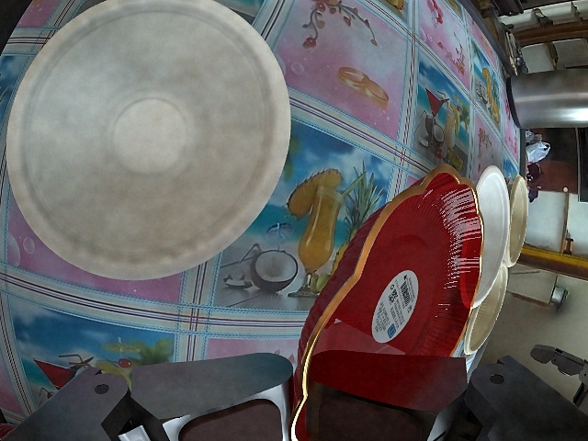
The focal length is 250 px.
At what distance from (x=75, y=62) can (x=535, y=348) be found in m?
0.685

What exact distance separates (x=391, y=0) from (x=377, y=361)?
0.318m

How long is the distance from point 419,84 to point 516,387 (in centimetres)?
26.1

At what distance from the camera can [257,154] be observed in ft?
0.364

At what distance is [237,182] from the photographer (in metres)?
0.114

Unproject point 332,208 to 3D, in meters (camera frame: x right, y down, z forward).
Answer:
(0.027, -0.009, 0.178)

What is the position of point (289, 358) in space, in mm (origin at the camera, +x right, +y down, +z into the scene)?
(-3, 109, 179)

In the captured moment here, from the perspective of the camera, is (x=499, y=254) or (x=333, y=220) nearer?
(x=333, y=220)

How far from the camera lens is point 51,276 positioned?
9.8 centimetres

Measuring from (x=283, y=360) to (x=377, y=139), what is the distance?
0.578 ft

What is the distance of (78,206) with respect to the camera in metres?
0.088

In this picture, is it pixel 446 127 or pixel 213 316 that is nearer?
pixel 213 316

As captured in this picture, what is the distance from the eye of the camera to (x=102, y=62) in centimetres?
8.5

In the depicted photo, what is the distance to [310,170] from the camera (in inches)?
6.56

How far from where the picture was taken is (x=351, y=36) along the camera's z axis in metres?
0.169

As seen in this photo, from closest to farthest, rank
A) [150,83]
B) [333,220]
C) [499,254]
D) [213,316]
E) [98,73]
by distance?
[98,73] < [150,83] < [213,316] < [333,220] < [499,254]

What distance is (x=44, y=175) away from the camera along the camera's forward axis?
0.071 meters
